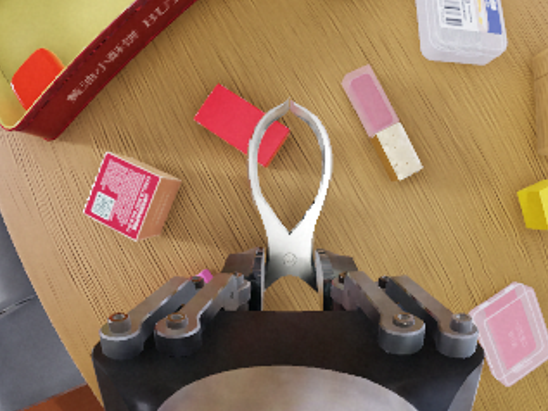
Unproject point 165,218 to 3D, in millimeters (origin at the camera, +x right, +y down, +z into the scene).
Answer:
(-78, 10, 279)

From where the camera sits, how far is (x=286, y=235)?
184 millimetres

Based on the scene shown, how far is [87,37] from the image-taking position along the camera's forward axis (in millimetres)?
282

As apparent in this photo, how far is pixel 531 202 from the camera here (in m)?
0.253

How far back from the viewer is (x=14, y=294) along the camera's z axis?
555 millimetres

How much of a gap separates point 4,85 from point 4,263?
0.416 m

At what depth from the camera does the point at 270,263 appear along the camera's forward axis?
0.607 ft

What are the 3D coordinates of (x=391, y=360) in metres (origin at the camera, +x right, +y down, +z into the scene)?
(0.026, 0.035, 0.081)

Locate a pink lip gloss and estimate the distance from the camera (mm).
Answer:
[389,151], 254 mm

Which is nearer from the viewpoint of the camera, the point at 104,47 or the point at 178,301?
the point at 178,301

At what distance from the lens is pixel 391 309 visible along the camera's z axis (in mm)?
92

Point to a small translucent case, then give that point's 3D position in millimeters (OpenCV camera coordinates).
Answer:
[516, 306], at (175, 77, 247)

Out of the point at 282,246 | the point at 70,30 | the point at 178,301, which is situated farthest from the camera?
the point at 70,30

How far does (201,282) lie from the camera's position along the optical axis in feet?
0.414

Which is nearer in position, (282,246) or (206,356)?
(206,356)

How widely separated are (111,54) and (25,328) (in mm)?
600

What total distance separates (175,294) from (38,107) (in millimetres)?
210

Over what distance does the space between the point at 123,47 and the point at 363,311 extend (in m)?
0.252

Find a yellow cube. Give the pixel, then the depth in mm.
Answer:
[545, 199], 239 mm

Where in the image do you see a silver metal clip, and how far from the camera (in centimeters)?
[282, 246], 18.5 centimeters

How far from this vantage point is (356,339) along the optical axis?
0.298 ft

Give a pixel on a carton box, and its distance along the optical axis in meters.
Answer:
(139, 216), 0.236 meters
